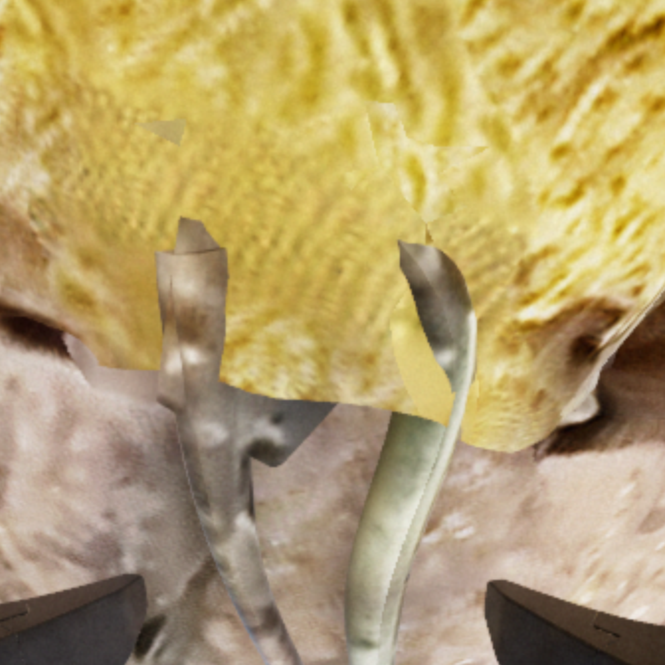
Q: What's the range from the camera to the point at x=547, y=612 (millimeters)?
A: 104 mm
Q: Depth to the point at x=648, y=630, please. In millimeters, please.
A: 84 mm
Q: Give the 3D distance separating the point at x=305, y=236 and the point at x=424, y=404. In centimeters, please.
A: 4.4 cm
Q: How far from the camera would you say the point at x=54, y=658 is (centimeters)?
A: 9.2 cm
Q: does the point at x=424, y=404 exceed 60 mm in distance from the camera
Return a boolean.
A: true
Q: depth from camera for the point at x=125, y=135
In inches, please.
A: 4.0 in
